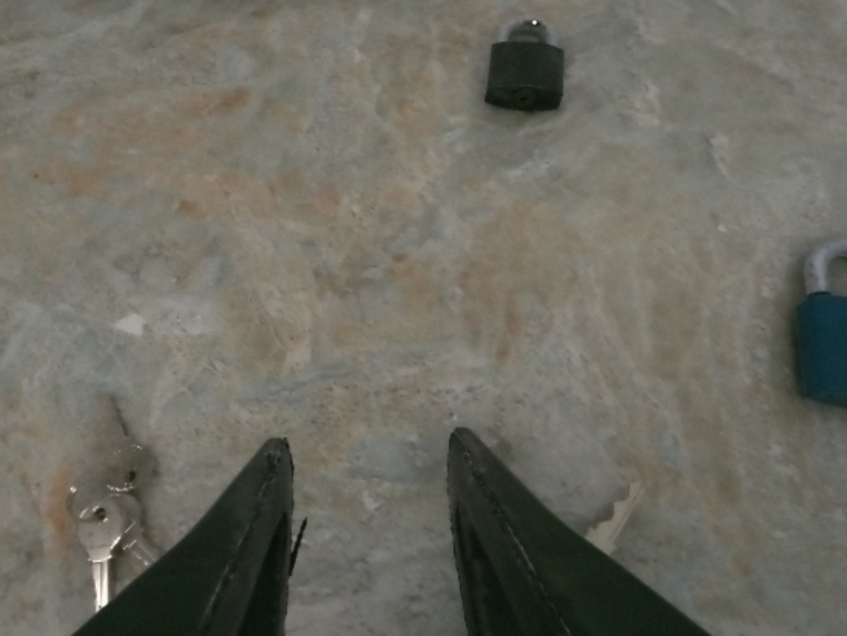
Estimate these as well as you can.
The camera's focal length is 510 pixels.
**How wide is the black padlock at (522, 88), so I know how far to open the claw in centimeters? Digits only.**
3.2

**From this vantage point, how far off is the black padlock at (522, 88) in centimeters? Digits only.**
21.3

